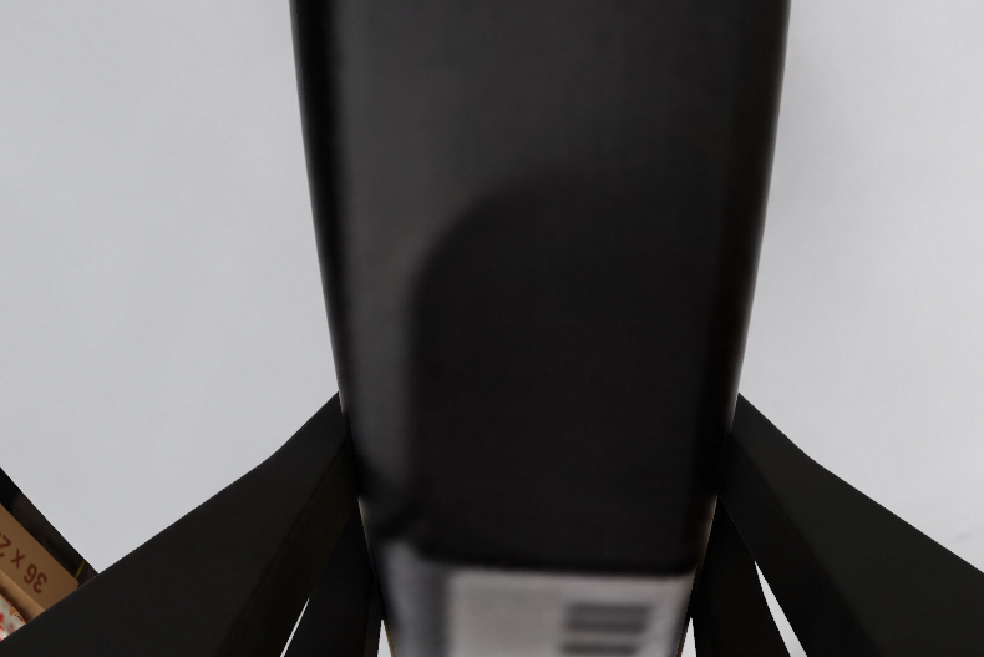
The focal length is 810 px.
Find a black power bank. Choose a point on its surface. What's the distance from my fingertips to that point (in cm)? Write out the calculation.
Where the fingertips would meet: at (537, 392), depth ~ 11.9 cm
Black power bank: at (538, 334), depth ~ 7.7 cm
Forward = object depth - fingertip depth = 7.7 - 11.9 = -4.2 cm
Right of the fingertips ~ 0.0 cm
Down from the fingertips ~ -1.1 cm
Total distance = sqrt(forward**2 + right**2 + down**2) = sqrt((-4.2)**2 + 0.0**2 + (-1.1)**2) = 4.3 cm
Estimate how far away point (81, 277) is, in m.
0.196
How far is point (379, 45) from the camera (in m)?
0.063
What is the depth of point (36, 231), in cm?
18.9
